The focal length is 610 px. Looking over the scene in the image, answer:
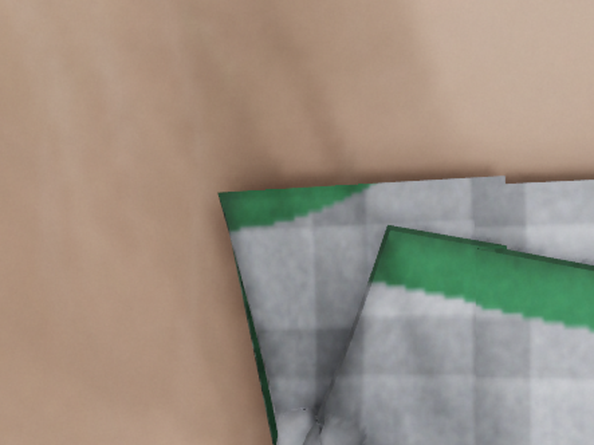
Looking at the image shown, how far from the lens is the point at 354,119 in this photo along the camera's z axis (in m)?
0.162

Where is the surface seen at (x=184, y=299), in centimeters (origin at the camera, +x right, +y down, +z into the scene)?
(-3.1, 2.2, 17.5)

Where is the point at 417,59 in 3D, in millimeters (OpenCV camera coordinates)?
(31, -41, 157)

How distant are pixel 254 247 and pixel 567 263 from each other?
0.077m

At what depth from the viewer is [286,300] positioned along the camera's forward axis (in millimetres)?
157

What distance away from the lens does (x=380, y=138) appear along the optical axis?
16.0 centimetres

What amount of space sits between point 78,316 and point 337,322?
0.263 feet

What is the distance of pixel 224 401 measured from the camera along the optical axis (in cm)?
17.1

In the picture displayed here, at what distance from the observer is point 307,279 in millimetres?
155

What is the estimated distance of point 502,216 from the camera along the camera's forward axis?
0.143 m

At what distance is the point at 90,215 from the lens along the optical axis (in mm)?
183

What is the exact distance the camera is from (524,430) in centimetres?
13.6

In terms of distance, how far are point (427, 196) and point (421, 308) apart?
0.028 m

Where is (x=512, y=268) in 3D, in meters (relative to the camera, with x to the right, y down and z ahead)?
(0.050, 0.011, 0.137)

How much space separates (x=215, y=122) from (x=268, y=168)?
0.020 metres

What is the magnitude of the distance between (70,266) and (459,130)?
0.117m

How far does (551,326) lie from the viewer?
13.5 cm
